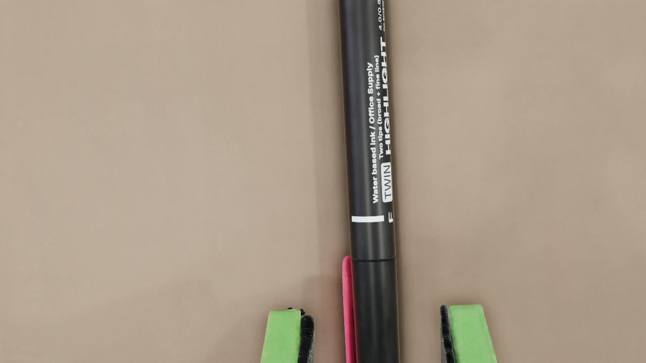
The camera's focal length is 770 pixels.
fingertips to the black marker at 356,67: 0.5 cm to the left, then 5.3 cm up, then 3.0 cm forward
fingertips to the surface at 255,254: 2.9 cm to the left, then 0.8 cm up, then 2.6 cm forward
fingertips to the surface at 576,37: 4.6 cm to the right, then 5.7 cm up, then 4.2 cm forward
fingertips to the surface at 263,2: 2.7 cm to the left, then 6.4 cm up, then 4.6 cm forward
